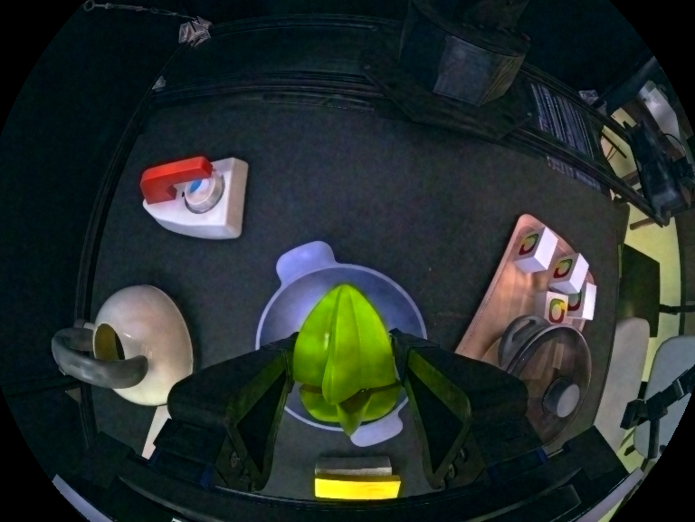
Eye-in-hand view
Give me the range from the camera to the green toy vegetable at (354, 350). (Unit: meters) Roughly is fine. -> About 0.10 m.
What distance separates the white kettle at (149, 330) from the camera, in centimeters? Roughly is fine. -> About 16 cm.
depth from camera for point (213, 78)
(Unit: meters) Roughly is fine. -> About 0.24 m.
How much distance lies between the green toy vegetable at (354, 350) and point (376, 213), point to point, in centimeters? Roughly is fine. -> About 16 cm.
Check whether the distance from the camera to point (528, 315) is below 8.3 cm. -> No.
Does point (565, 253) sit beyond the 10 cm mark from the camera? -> Yes.
